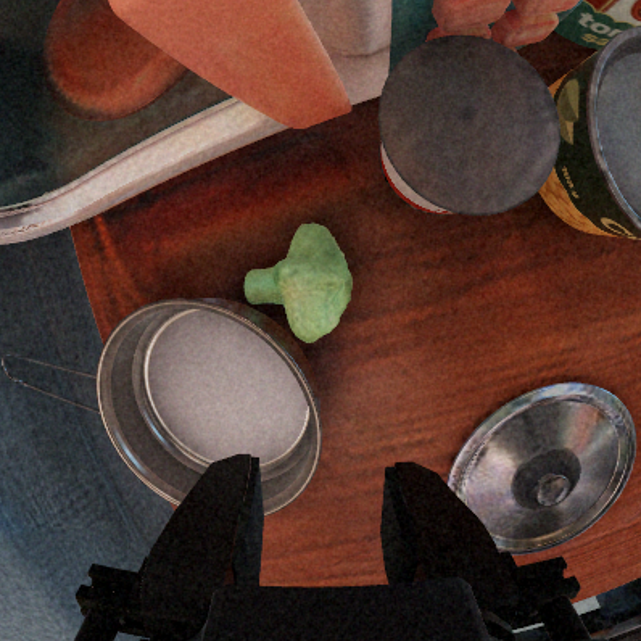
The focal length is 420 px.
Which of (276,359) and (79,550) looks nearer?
(276,359)

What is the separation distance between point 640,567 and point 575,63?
0.931 feet

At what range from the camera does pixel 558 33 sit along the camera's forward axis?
0.395 feet

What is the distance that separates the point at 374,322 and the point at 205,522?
0.105 metres

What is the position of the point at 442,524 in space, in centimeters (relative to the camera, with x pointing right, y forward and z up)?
(2.5, 7.8, -4.3)

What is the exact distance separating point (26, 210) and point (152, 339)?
79mm

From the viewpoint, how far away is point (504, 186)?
0.287 feet

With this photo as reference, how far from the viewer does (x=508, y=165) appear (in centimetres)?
8.6

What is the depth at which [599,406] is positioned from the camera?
15.5cm

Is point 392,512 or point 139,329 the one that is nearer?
point 392,512

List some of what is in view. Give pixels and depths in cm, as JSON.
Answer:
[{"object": "green broccoli", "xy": [308, 272], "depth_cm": 13.0}, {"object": "silver pot lid", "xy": [558, 454], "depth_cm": 16.1}]

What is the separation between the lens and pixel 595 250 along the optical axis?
0.466 ft

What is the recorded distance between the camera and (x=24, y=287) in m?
0.215

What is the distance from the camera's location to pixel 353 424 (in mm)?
175

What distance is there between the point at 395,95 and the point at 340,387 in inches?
4.61

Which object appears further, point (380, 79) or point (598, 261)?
point (598, 261)

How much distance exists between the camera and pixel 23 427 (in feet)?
0.641

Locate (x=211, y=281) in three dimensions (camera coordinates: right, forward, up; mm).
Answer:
(-45, 168, 16)
